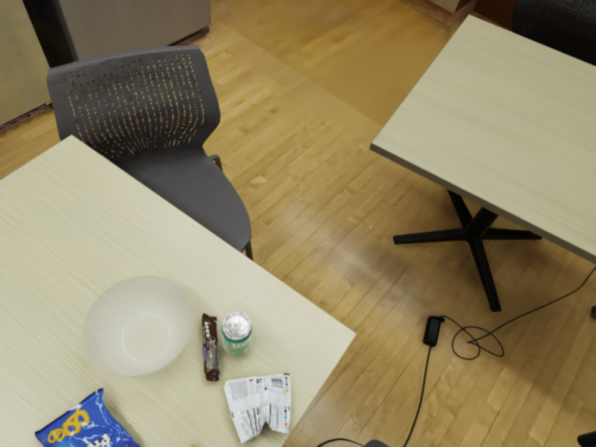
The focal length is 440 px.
**Question:** Please estimate how far the spot at pixel 331,313 lies from the translucent white bowl at pixel 157,326. I need it in centimetres.
**Answer:** 95

**Question:** distance from the brown snack bar at pixel 213,364 to the white snack bag at pixel 246,407? I need it in centimetres.
**Answer:** 11

**Question:** I'd like the distance from the camera to the brown snack bar at pixel 213,364. I need it in centimetres.
**Answer:** 87

**Question:** Is the white snack bag at pixel 246,407 out past 30 centimetres from the camera?
**Answer:** yep

**Question:** What's the 3D distance the green soda can at pixel 236,332 to the spot at pixel 529,270? I need it in centimetres.
**Answer:** 164

**Question:** Is the distance from the camera to the green soda can at pixel 236,332 greater than the distance to the spot at pixel 291,279?
**Answer:** nope

